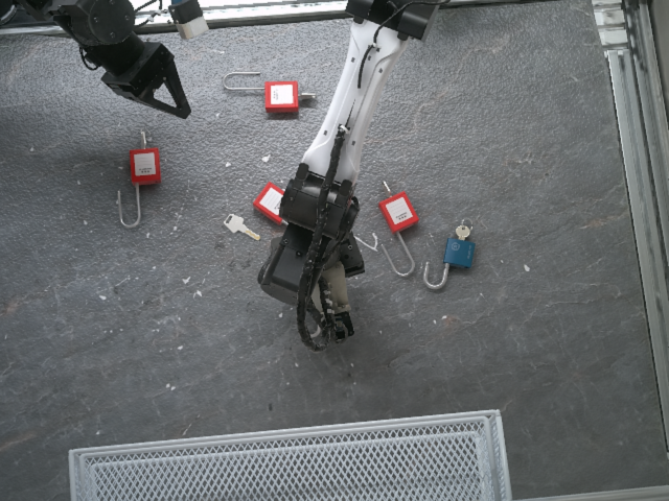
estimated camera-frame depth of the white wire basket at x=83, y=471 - 4.5 feet
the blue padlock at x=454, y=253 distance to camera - 6.0 feet
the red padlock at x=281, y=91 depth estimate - 6.1 feet
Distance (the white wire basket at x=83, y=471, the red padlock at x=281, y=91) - 2.2 feet
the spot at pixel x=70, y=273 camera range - 5.9 feet
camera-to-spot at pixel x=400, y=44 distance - 4.9 feet
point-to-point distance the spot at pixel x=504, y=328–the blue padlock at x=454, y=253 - 0.4 feet
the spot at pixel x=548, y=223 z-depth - 6.1 feet
